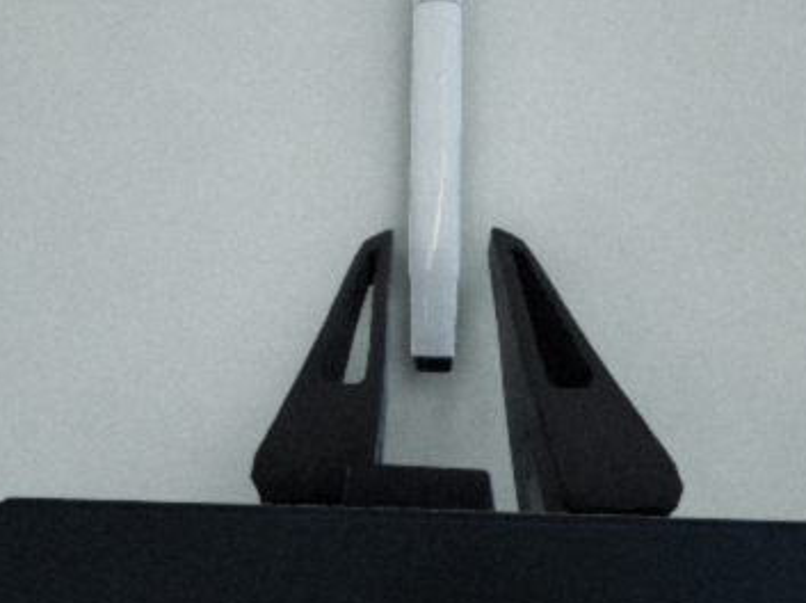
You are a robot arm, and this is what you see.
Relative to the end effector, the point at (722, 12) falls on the right.
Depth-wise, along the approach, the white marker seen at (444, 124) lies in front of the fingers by 0.03 m.
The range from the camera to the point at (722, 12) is 0.15 m.
